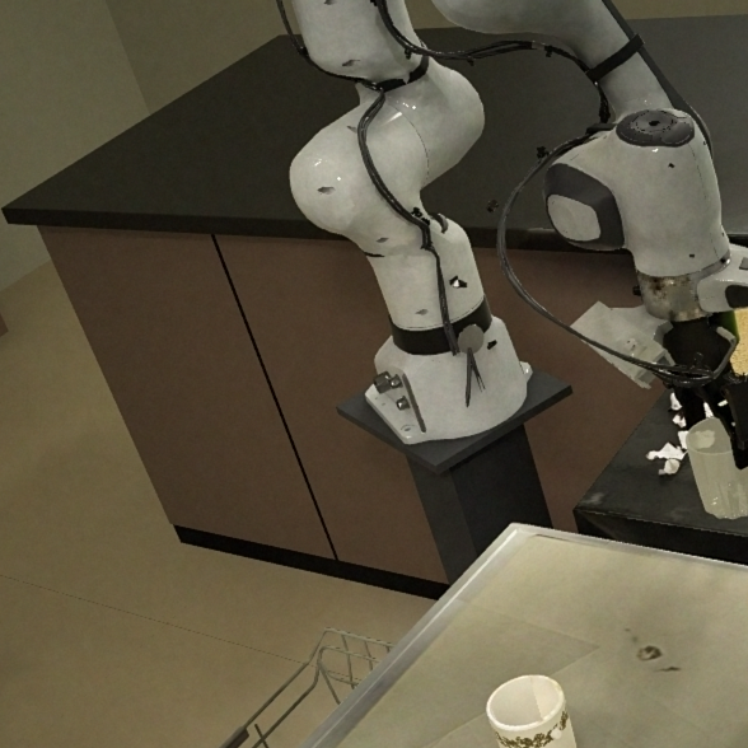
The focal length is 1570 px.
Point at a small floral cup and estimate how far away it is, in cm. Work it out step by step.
Position in the image: (546, 728)
Opposite edges: (496, 738), (569, 720)
Apparent size = sqrt((569 - 496)**2 + (738 - 720)**2) = 75 px
Real size ~ 6.4 cm
Distance = focal length * real size / apparent size = 1570 * 6.4 / 75 = 134.0 cm
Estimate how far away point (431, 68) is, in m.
1.649
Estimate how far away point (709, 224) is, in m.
1.390
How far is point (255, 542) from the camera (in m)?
3.320
